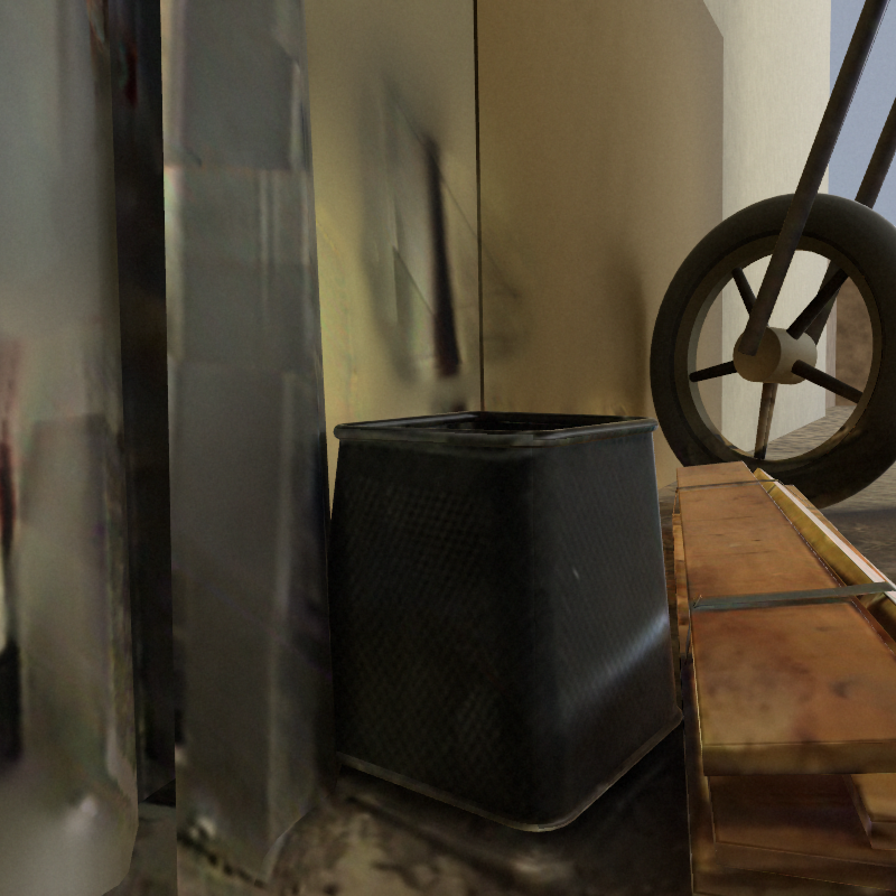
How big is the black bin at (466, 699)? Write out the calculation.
Real span ≈ 20.0 cm
Edge pixels: (330, 630), (668, 613)
Span in the image = √((668 - 330)² + (630 - 613)²) = 338 px
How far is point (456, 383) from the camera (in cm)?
91.6
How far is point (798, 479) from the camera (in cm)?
125.9
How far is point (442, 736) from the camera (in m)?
0.422
